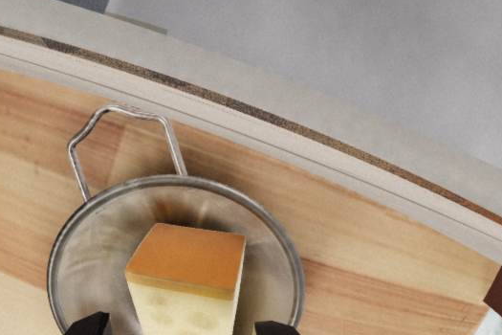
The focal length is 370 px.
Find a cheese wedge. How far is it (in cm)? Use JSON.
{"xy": [203, 300], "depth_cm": 11.5}
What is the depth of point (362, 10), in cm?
60.0
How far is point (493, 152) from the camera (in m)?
0.656
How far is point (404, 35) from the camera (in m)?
0.608
